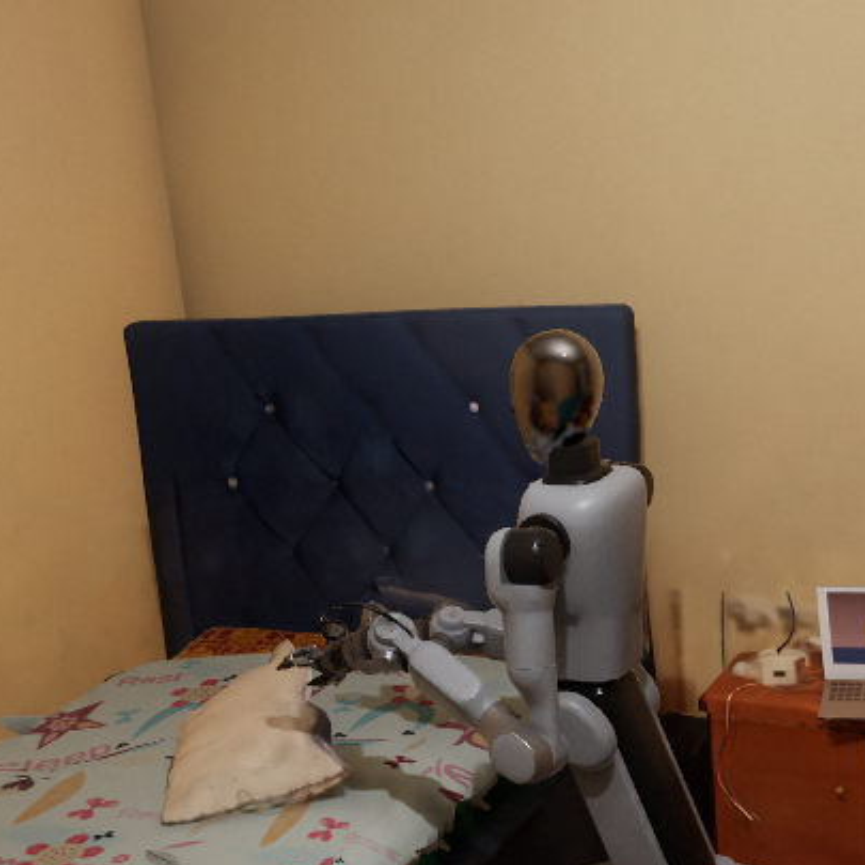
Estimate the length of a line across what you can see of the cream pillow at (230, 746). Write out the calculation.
True size ≈ 33.5 cm
Opposite edges: (167, 773), (321, 709)
Size in pixels = √((321 − 167)² + (773 − 709)²) = 167 px
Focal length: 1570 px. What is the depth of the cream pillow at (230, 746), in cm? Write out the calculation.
Distance from the camera = focal length × true size / size in pixels = 1570 × 33.5 / 167 = 314.9 cm
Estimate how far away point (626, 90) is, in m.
3.655
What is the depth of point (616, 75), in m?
3.658
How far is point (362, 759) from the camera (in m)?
3.263
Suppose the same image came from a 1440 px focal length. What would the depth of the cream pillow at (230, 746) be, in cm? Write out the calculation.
Distance from the camera = focal length × true size / size in pixels = 1440 × 33.5 / 167 = 288.9 cm
